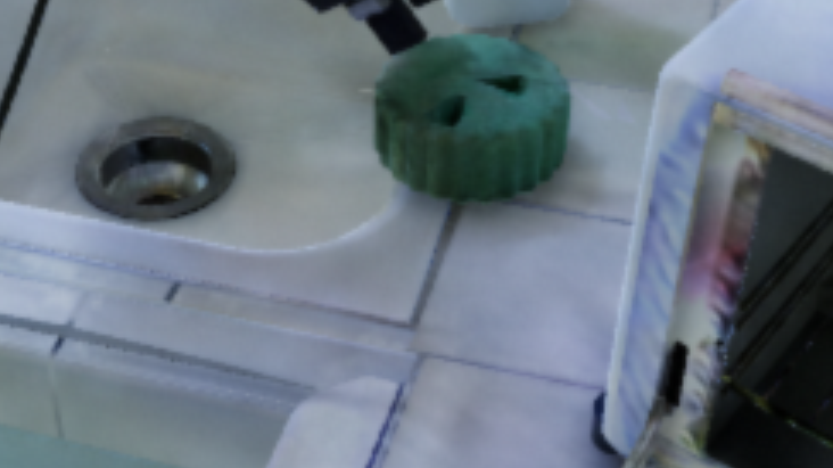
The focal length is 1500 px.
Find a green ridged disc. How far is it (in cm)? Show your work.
Position in the image: (510, 107)
Edges: (375, 119), (570, 119)
Span in pixels = 570 - 375 = 195 px
True span: about 9.7 cm
Distance from the camera = focal length * true span / span in pixels = 1500 * 9.7 / 195 = 74.6 cm
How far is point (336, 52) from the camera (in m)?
1.16
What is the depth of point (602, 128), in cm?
79.7
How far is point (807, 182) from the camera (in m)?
0.54
